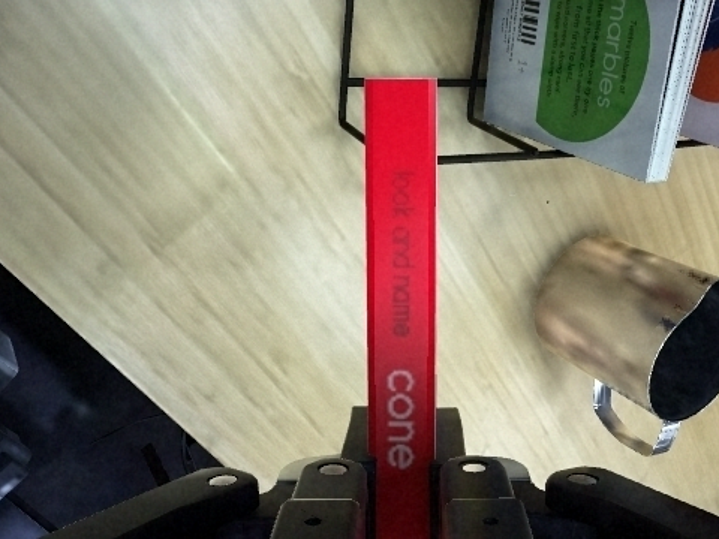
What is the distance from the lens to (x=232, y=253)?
357 mm

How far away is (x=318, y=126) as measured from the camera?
353 millimetres

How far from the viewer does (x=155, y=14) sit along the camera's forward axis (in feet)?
1.001

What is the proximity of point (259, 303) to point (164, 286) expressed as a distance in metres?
0.045

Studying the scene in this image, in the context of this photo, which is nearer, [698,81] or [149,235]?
[149,235]

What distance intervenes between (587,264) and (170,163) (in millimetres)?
225

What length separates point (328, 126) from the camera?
1.165ft

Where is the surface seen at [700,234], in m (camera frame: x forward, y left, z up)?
(0.503, -0.210, 0.022)

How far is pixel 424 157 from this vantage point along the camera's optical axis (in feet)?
0.487

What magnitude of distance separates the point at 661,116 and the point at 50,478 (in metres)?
1.126

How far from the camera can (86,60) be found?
0.985 ft

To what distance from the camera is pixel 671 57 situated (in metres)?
0.291

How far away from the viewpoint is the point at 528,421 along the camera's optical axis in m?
0.492

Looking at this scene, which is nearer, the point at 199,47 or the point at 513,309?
the point at 199,47

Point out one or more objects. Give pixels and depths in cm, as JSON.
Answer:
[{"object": "silver container", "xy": [629, 334], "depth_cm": 40.0}, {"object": "black wire rack", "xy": [532, 151], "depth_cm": 34.3}]

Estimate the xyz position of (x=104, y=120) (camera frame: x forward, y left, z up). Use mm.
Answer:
(311, 94, 55)

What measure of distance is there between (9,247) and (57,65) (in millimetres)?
69

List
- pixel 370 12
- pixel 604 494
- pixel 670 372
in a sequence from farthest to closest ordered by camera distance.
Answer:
1. pixel 670 372
2. pixel 370 12
3. pixel 604 494
